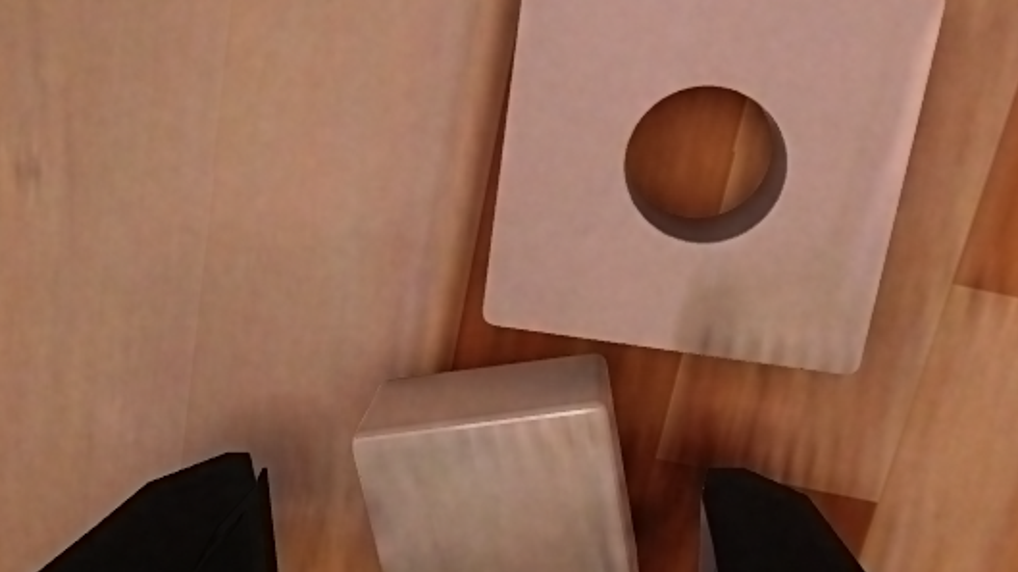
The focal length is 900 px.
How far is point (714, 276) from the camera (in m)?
0.101
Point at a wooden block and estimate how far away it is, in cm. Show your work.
Position in the image: (570, 214)
Endpoints: (506, 125), (904, 181)
Span in the image = sqrt((904 - 506)^2 + (181 - 125)^2) = 402 px
Real span: about 4.4 cm
Distance from the camera = focal length * real span / span in the image = 900 * 4.4 / 402 = 9.9 cm
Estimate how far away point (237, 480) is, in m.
0.093
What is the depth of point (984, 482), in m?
0.118
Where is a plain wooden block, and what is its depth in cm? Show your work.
Position in the image: (534, 470)
Endpoints: (369, 521), (627, 487)
Span in the image = sqrt((627 - 369)^2 + (521 - 487)^2) = 260 px
Real span: about 3.0 cm
Distance from the camera = focal length * real span / span in the image = 900 * 3.0 / 260 = 10.4 cm
